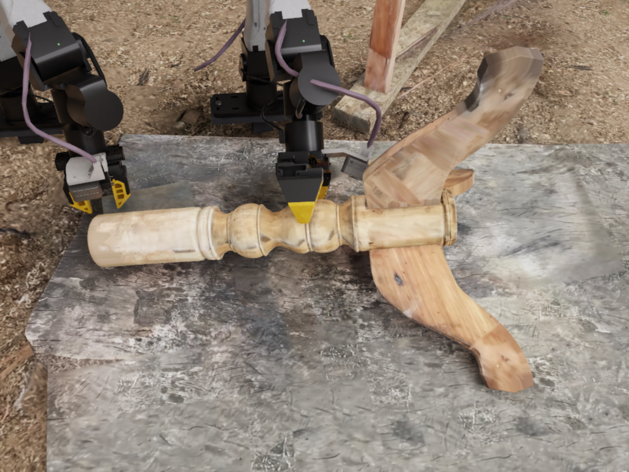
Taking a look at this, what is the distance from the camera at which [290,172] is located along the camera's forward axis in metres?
0.715

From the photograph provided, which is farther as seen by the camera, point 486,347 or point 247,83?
point 247,83

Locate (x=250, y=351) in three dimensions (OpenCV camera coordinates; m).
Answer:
(-0.088, 0.160, 0.733)

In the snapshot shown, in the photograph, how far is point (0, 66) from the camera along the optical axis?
0.896 metres

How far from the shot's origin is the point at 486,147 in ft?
3.451

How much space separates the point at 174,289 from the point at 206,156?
30.2 centimetres

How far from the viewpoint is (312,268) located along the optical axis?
832 mm

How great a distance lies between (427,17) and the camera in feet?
4.529

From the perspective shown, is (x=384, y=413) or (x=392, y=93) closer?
(x=384, y=413)

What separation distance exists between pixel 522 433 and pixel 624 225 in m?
0.463

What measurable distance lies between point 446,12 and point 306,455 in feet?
3.930

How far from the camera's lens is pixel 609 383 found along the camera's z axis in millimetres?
730

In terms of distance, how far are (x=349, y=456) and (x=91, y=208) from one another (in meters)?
0.572

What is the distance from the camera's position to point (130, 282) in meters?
0.798

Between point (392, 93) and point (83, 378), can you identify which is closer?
point (83, 378)

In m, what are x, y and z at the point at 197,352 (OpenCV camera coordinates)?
(-0.160, 0.159, 0.728)

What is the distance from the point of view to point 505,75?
567mm
